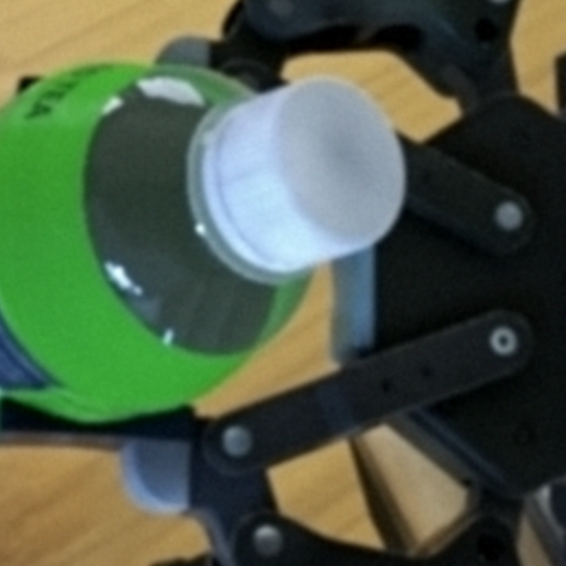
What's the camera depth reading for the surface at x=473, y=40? 393 millimetres
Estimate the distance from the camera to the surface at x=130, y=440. 366 millimetres
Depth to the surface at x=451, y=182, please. 381 millimetres
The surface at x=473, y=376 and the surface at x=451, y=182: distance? 39 millimetres
